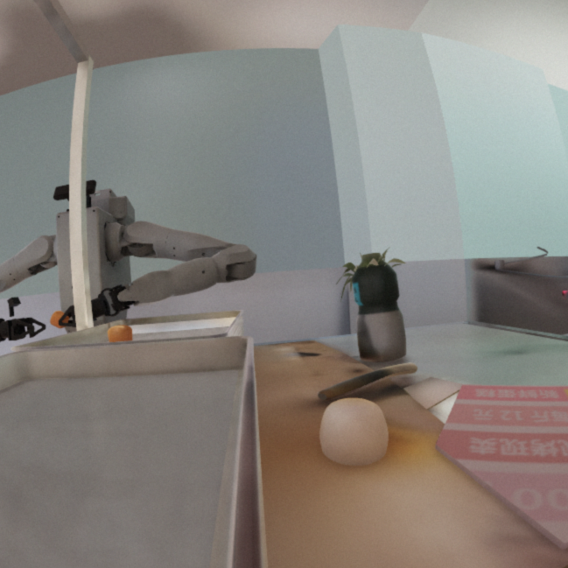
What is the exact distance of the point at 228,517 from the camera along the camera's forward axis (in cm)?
15.9

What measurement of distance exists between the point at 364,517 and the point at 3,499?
0.253 m

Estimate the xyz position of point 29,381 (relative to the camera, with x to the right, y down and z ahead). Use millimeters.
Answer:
(-398, 147, 471)

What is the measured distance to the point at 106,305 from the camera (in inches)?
41.17

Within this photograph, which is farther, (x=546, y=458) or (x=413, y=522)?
(x=546, y=458)

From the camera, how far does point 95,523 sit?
0.146m

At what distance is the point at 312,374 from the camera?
2.334 ft

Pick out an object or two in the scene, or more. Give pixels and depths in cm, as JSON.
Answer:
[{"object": "pinkish-beige rounded block", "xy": [355, 431], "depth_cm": 32.7}, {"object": "plant", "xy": [371, 298], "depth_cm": 78.8}, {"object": "knife", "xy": [348, 389], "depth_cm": 54.5}]

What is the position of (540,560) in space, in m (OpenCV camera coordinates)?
(0.163, 0.166, 0.145)

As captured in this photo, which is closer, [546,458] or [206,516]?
[206,516]

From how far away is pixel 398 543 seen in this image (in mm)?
199

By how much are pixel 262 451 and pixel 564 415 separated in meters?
0.366

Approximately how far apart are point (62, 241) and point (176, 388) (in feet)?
3.541

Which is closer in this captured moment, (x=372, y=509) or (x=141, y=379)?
(x=372, y=509)

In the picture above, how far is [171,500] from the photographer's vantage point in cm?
17.7

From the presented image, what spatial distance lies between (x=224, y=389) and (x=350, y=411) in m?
0.151

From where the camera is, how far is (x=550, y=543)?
0.511ft

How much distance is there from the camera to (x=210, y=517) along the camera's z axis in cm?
16.0
